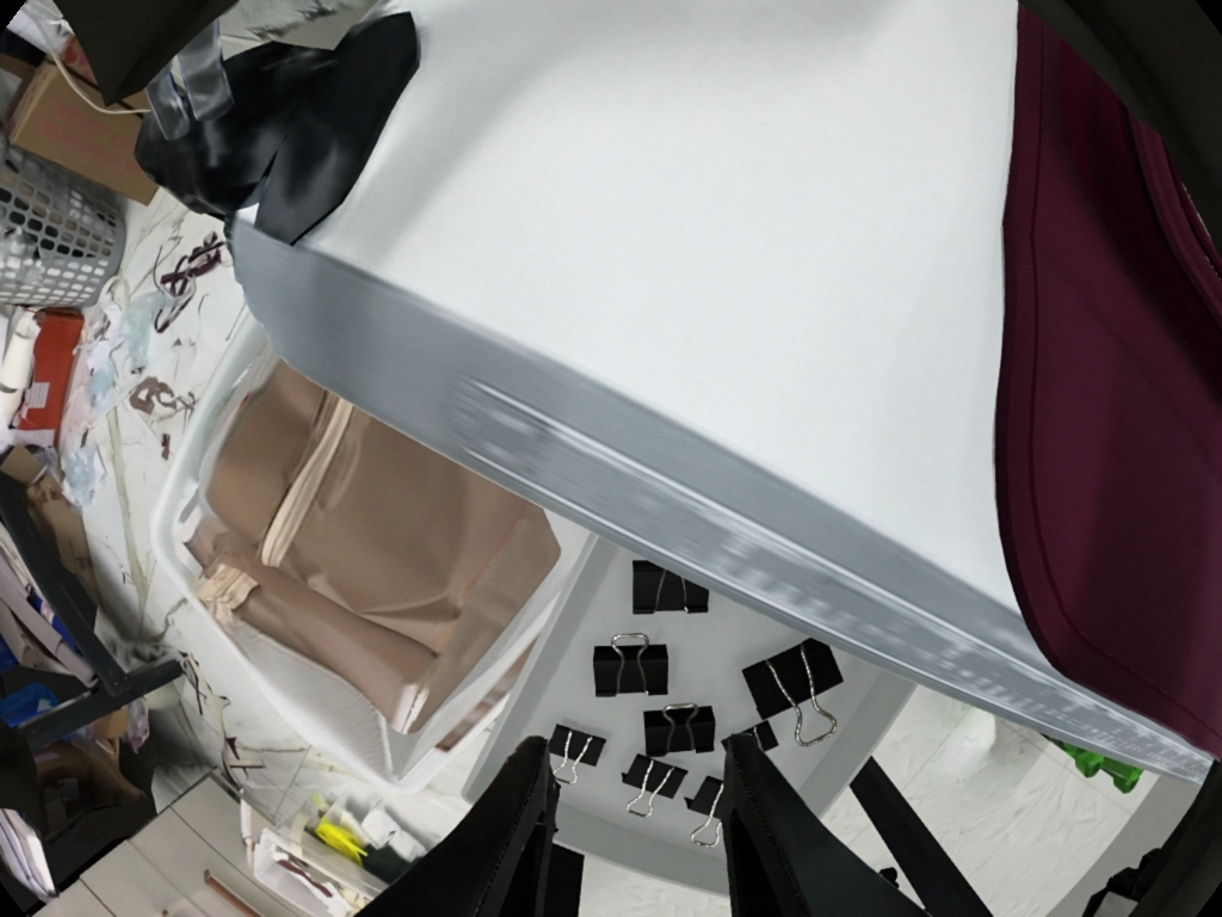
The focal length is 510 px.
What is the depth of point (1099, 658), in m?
0.07
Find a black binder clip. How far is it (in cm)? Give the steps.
Pixel: (634, 671)
Opposite edges: (593, 666), (668, 663)
Span in the image = sqrt((668 - 593)**2 + (666 - 663)**2) = 75 px
True span ~ 2.5 cm
Depth = focal length * true span / span in the image = 510 * 2.5 / 75 = 17.0 cm
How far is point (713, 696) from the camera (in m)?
0.17
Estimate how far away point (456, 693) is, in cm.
31.8
